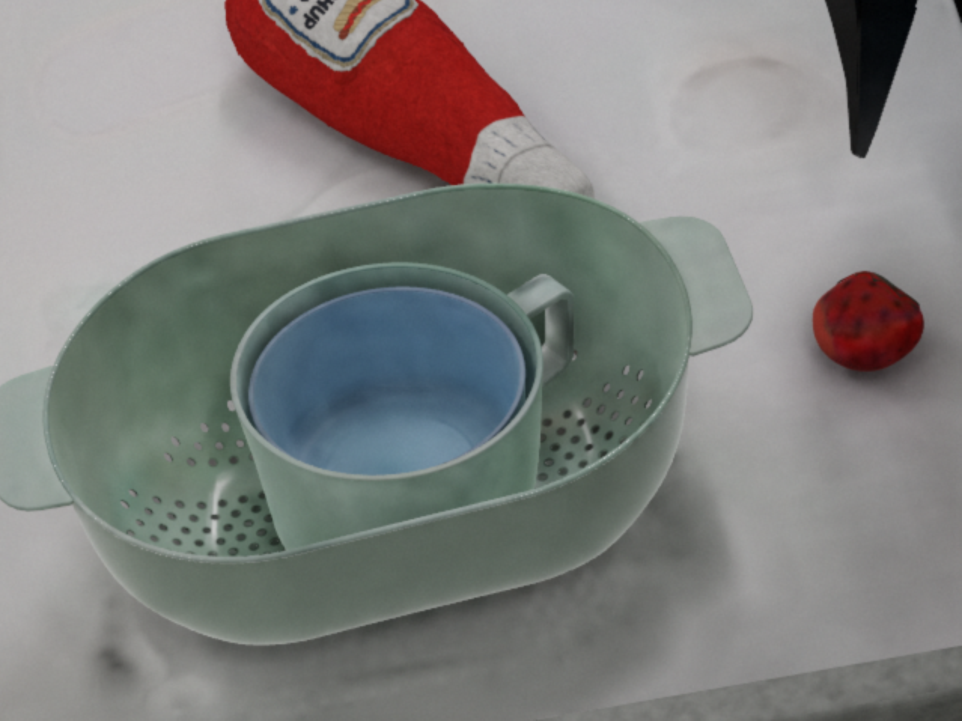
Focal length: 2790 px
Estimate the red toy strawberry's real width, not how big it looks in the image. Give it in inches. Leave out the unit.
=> 1.7
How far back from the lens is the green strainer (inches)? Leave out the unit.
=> 47.4
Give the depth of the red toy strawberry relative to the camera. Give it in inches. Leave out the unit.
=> 46.9
